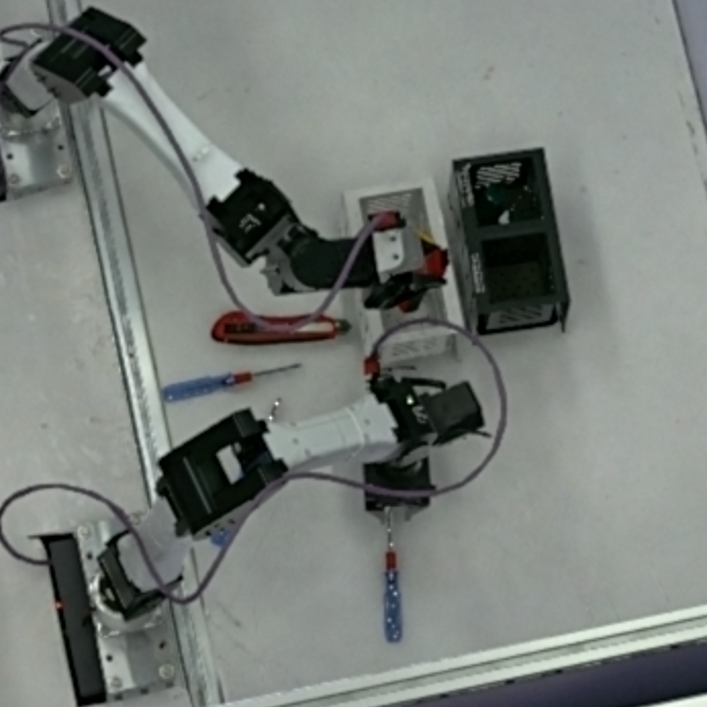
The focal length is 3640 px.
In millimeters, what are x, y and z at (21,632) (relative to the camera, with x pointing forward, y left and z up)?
(4187, 381, -320)

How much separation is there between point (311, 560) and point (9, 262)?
0.51m

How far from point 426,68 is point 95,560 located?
0.73 meters

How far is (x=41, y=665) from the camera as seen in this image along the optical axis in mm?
4177

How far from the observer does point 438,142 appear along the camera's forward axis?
435.9cm

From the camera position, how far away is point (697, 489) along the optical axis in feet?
13.93

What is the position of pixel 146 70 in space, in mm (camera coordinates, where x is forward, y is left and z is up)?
(3892, 221, 302)

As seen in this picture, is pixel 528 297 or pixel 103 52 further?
pixel 528 297

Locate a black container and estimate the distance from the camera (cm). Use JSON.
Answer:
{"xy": [493, 252], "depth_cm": 423.8}

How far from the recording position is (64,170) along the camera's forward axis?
169.53 inches

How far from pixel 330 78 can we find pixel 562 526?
0.62 meters

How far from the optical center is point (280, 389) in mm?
4272

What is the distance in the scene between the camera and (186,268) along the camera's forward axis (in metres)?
4.31

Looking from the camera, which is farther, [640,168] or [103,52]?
[640,168]

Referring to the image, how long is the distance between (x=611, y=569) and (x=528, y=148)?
52.4cm

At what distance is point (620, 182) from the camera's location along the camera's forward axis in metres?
4.35

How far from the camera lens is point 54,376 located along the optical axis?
427.1 cm

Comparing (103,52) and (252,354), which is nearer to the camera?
(103,52)
